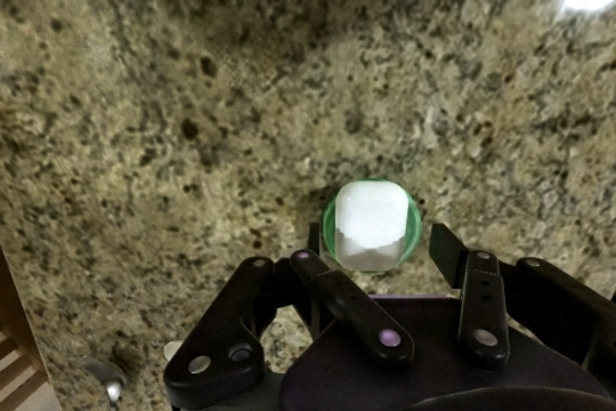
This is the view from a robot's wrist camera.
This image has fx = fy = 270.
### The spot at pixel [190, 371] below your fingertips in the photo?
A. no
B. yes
B

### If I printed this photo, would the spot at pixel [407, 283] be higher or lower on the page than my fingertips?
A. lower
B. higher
A

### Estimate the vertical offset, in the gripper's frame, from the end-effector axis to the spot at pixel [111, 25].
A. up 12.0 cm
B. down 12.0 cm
A

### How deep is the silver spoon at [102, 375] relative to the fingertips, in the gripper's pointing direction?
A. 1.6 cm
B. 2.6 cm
B

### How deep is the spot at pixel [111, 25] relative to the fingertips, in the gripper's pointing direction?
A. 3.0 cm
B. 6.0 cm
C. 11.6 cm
A

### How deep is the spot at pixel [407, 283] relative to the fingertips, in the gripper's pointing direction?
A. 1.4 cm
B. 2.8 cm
B

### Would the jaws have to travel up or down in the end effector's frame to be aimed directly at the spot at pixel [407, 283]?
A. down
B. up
A

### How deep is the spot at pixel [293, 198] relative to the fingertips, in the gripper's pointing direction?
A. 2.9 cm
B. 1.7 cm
A

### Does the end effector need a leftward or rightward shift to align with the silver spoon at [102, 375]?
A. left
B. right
A

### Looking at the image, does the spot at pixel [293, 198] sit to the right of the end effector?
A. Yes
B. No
B

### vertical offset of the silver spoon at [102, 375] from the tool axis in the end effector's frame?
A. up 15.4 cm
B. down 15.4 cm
B

